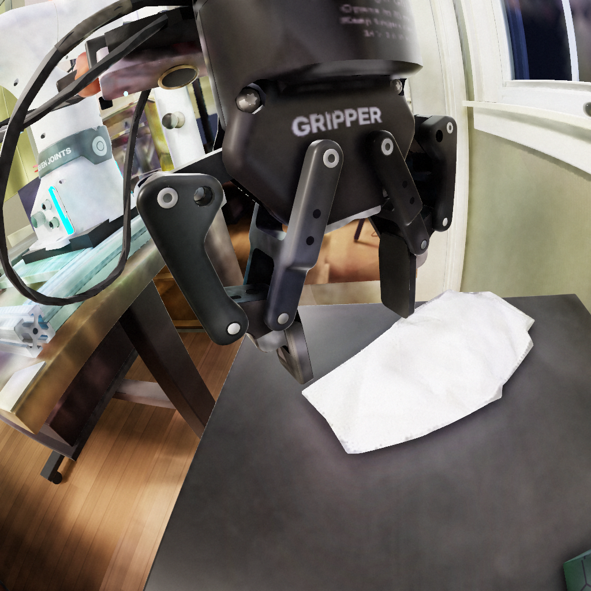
Of the white tissue at (406, 381) and pixel (128, 585), the one with the larger depth is pixel (128, 585).
Pixel (366, 153) is at a depth of 9.9 centimeters.
As for pixel (516, 231) and pixel (449, 356), the farther away is pixel (516, 231).
Between pixel (452, 350) and pixel (341, 206), the one more in the foreground is pixel (341, 206).
The straight-line distance between pixel (452, 350) and the white tissue at (406, 381) is 4.6 centimeters.
The z-distance from the camera to pixel (96, 487) is 76.3 centimeters.
